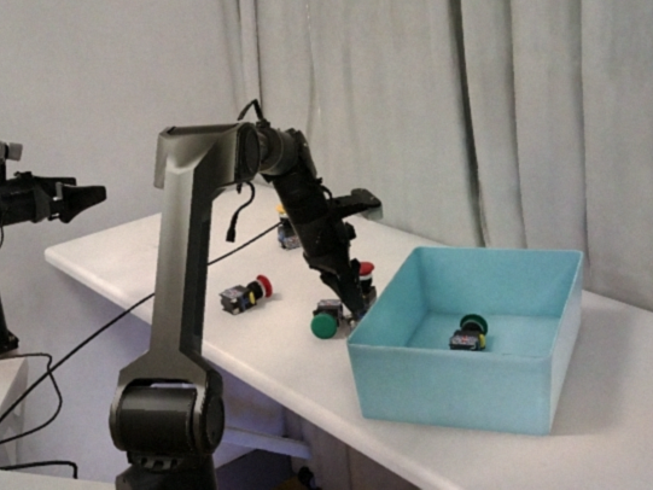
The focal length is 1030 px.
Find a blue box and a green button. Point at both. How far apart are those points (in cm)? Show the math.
Blue box: at (436, 297), depth ≈ 148.9 cm
Green button: at (327, 328), depth ≈ 144.1 cm
Gap across the image ≈ 16.2 cm
Depth gap = 148.9 − 144.1 = 4.8 cm
Total distance = √(gap across the image² + depth gap²) = √(16.2² + 4.8²) = 16.9 cm
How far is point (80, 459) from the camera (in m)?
2.074
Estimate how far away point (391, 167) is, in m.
1.797
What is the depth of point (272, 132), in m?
1.236
